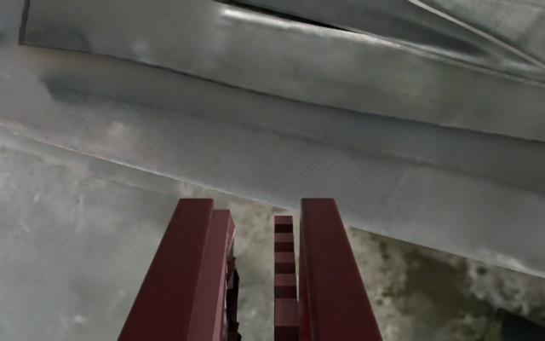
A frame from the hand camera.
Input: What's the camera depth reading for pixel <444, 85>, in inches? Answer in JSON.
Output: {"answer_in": 16.0}
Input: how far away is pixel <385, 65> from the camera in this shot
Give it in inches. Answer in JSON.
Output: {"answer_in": 16.1}
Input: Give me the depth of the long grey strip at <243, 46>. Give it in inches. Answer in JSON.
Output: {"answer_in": 16.2}
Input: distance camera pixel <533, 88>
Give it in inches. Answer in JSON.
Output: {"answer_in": 16.0}
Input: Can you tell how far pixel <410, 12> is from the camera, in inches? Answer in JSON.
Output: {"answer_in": 16.0}
